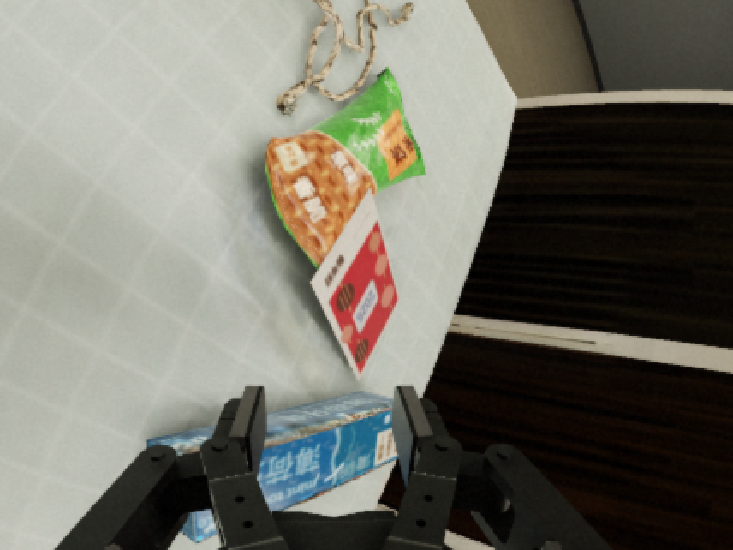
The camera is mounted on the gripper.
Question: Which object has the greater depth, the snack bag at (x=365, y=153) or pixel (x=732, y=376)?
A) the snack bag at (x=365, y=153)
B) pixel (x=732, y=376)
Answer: B) pixel (x=732, y=376)

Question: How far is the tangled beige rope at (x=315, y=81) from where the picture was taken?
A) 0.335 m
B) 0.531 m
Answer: A) 0.335 m

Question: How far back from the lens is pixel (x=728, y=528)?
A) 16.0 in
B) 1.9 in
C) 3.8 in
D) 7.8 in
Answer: A) 16.0 in

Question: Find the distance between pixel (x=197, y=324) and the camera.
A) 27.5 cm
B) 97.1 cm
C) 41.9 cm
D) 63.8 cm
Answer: A) 27.5 cm

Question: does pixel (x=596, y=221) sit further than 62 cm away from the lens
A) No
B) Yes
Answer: B) Yes

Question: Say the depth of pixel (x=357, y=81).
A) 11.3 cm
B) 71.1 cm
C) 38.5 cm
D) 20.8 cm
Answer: C) 38.5 cm

